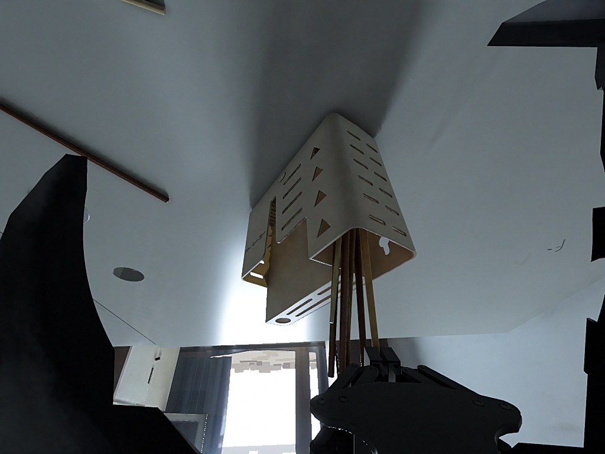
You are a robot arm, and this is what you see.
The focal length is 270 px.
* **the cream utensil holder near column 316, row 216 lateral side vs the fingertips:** left
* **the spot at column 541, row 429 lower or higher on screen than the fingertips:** lower
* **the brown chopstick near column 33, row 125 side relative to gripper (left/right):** left
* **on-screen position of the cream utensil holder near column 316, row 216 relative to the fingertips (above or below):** above
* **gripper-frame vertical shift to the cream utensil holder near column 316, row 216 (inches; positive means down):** -4
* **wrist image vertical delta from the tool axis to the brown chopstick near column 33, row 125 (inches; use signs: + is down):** -8
